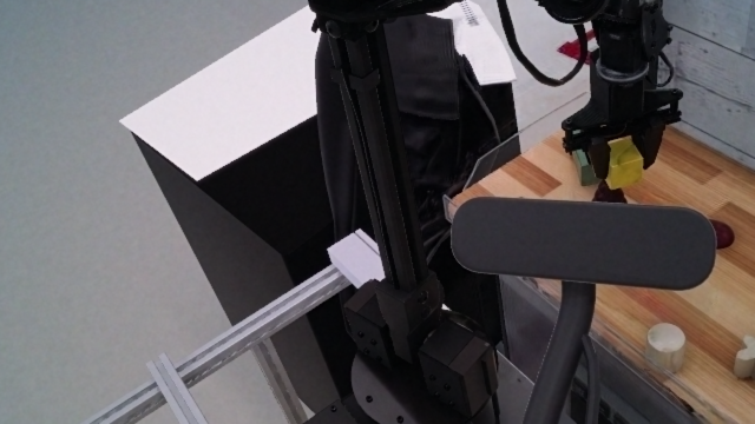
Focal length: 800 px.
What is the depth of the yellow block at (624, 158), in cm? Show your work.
Physical size ≈ 4.2 cm
Edges: (624, 138), (624, 187)
Apparent size = 187 − 138 = 49 px
Distance = focal length × physical size ÷ apparent size = 800 × 4.2 ÷ 49 = 68.6 cm
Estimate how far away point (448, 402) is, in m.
0.521
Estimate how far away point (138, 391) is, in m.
0.743
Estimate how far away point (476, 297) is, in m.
1.225
